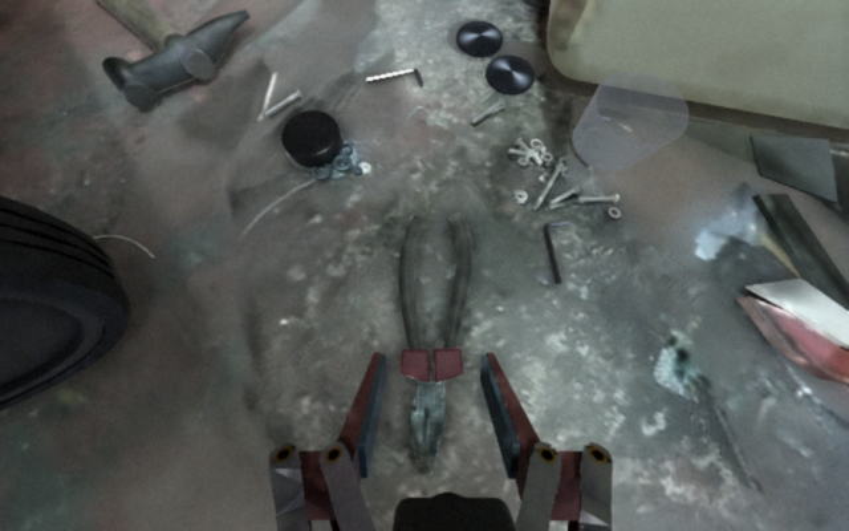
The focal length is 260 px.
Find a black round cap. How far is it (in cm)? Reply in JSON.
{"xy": [499, 78], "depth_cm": 24.3}
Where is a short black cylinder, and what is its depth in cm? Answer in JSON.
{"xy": [305, 129], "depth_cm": 21.3}
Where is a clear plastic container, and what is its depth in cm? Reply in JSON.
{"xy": [601, 140], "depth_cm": 19.7}
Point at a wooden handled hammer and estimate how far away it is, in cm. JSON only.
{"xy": [206, 39], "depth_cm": 23.1}
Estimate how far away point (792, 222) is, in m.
0.21
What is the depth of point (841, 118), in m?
0.21
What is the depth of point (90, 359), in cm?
16.8
